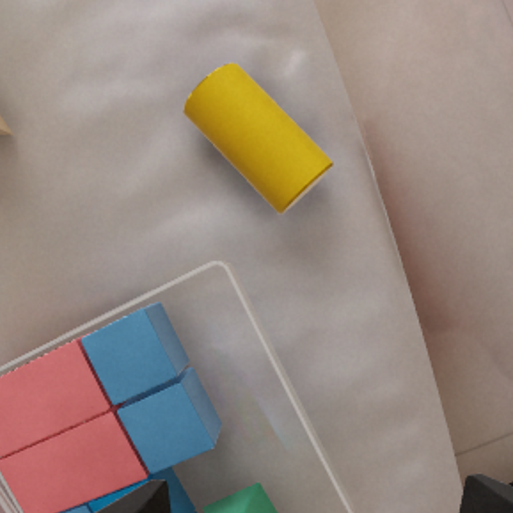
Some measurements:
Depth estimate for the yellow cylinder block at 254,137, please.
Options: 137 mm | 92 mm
137 mm
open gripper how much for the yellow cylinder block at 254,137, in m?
0.019 m
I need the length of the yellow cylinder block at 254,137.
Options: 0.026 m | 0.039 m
0.039 m
